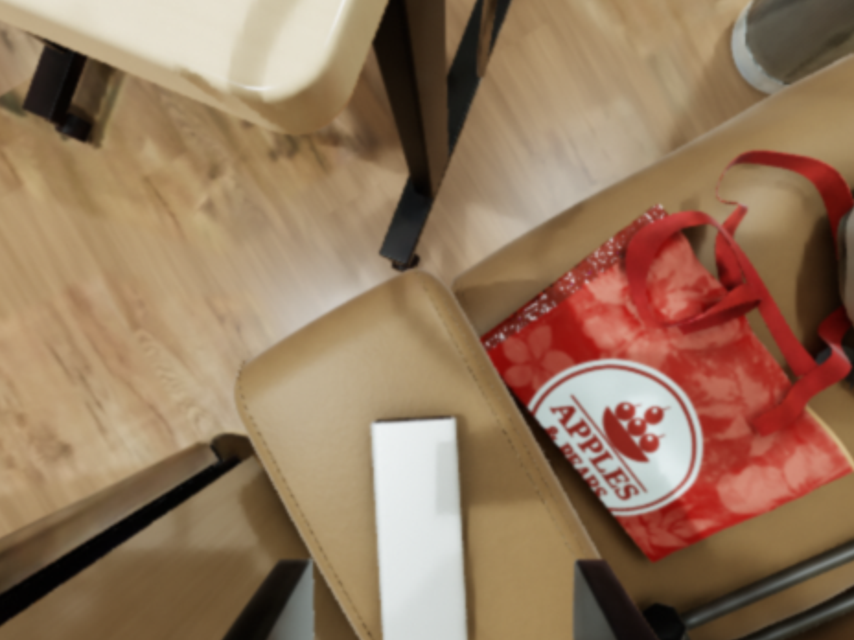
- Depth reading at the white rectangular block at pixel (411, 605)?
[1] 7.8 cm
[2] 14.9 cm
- 2
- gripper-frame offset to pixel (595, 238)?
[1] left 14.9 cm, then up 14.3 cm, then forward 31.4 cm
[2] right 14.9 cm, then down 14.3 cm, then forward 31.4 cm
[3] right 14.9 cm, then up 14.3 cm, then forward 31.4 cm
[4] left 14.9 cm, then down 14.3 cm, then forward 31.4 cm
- 3
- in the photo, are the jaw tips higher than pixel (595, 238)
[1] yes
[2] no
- 2
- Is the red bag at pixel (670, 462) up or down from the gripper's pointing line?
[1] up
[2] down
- 2
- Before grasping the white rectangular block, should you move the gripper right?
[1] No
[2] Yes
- 1
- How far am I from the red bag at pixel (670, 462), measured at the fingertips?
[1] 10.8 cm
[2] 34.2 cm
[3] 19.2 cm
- 2
